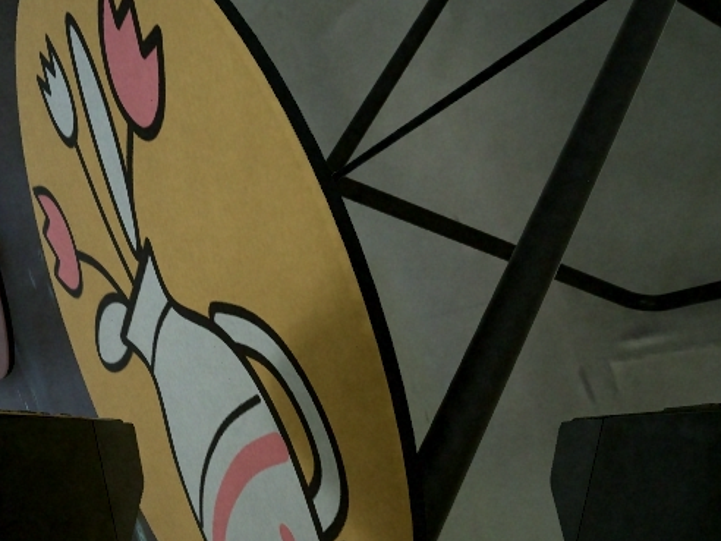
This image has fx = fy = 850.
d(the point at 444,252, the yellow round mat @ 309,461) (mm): 1155
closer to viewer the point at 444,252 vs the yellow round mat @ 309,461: yellow round mat @ 309,461
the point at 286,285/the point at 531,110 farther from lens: point at 531,110
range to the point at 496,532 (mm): 1384
